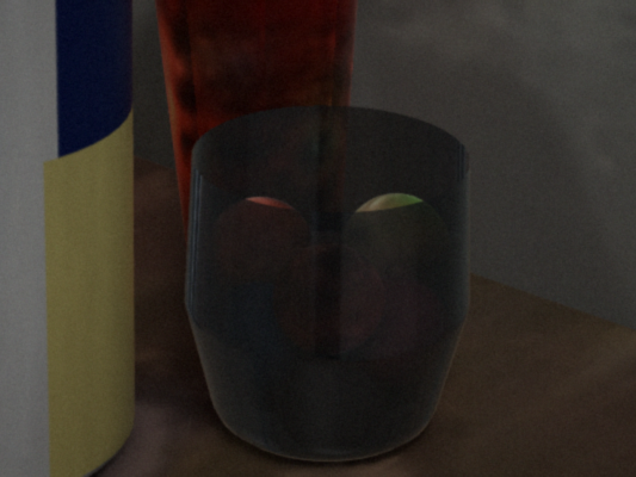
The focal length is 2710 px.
From the viewpoint of this photo, point 29,266 is 732 millimetres away.
The camera sees point 22,132 at a depth of 715 millimetres.
Of point 30,458 and point 479,243, the one nearer the lens is point 30,458.
Point 193,364 has a depth from the camera of 845 millimetres.
The camera sees point 459,128 at a depth of 899 millimetres.
From the viewpoint of this photo, point 464,378 is 840 millimetres away.
